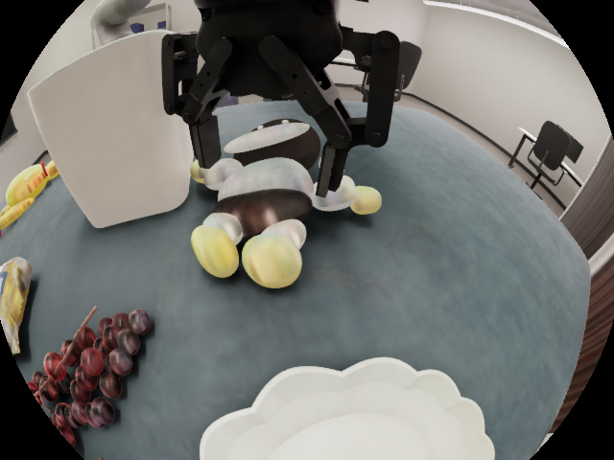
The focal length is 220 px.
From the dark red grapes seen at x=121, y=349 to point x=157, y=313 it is 4.0 centimeters.
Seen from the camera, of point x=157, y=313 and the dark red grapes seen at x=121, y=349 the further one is point x=157, y=313.
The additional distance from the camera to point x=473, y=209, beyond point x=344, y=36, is 16.8 centimeters.
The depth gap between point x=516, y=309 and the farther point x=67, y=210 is 3.1 centimeters.
